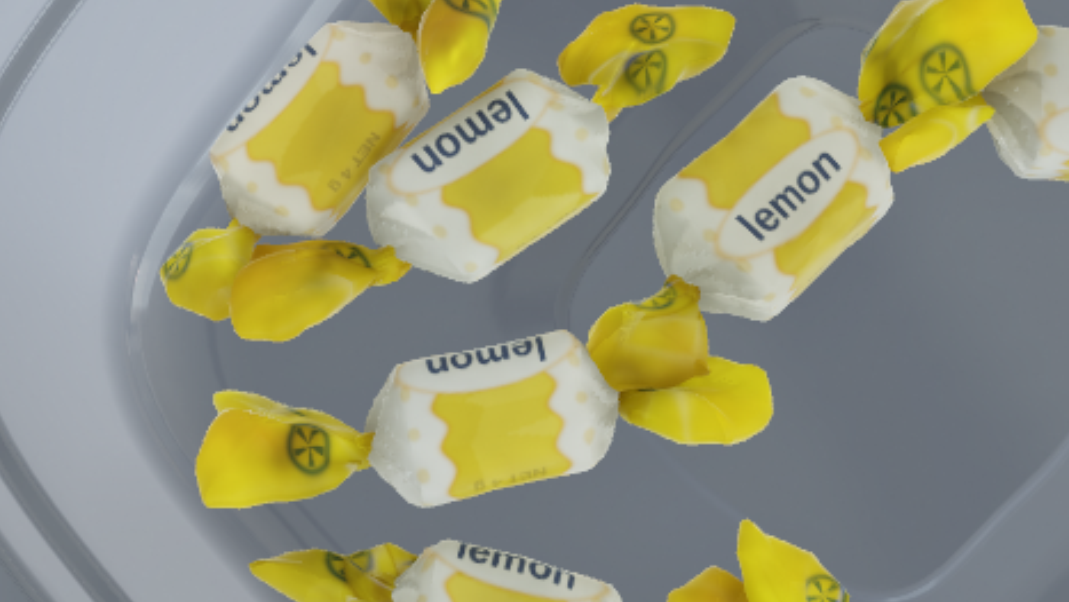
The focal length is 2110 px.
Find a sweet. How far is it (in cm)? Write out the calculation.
Pixel: (735, 252)
Endpoints: (748, 114), (858, 240)
Size in pixels = √((858 - 748)² + (240 - 114)²) = 167 px
Actual size ≈ 1.8 cm
Depth = focal length × actual size / size in pixels = 2110 × 1.8 / 167 = 22.7 cm
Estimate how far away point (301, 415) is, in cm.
21.5
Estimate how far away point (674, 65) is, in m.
0.22
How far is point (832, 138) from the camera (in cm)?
21.3
